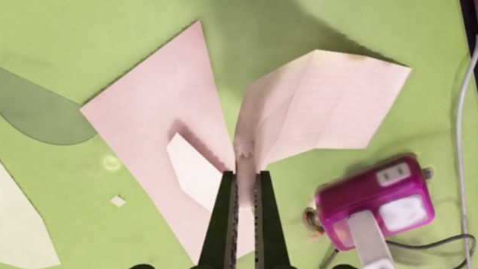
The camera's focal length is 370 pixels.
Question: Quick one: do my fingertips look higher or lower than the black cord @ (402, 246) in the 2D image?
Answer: higher

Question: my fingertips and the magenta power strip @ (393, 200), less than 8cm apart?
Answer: no

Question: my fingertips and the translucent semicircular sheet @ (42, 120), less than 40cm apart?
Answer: yes

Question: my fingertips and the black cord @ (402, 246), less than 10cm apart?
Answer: no

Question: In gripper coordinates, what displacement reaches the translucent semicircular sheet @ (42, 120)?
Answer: left by 17.6cm, down by 1.1cm and forward by 12.9cm

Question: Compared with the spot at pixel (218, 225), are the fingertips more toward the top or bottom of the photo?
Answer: top

